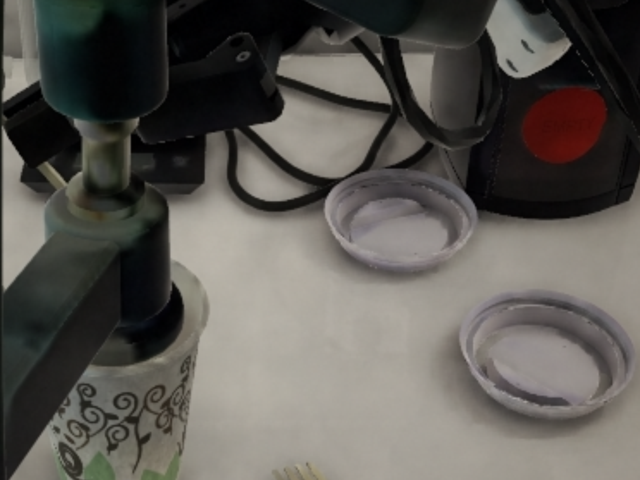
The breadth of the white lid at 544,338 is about 9.1 cm.
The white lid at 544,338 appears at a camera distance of 75.0 cm.
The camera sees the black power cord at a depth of 87.0 cm.
